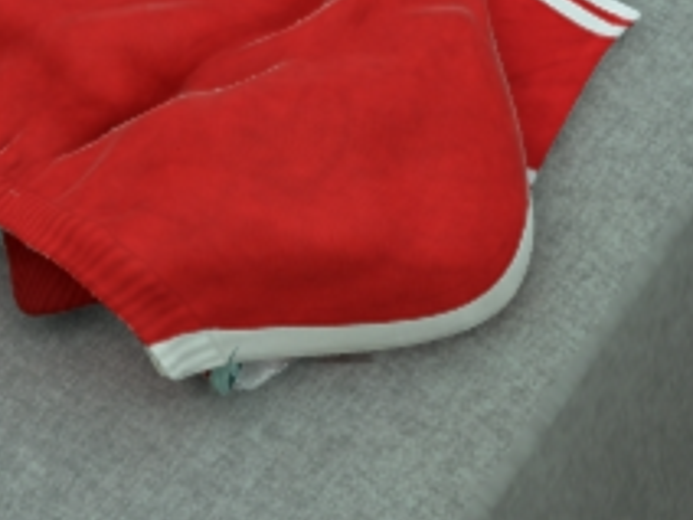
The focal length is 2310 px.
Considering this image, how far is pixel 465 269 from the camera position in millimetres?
837

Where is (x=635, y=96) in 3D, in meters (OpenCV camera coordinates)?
(0.112, -0.063, 0.904)

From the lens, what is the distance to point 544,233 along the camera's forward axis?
2.883 ft

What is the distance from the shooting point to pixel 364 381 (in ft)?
2.80

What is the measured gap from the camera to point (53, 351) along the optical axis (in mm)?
871

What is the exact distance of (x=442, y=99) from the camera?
0.85 metres

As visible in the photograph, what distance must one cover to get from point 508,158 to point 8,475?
21.9 centimetres

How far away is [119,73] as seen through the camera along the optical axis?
853mm

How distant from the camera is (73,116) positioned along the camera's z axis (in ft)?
2.81

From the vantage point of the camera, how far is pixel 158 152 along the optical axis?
830 mm

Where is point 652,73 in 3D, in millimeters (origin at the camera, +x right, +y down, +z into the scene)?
(119, -73, 909)

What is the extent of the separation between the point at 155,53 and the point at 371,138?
88 millimetres

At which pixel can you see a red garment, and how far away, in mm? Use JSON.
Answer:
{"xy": [292, 178], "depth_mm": 820}

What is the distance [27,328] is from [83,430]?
0.05 meters
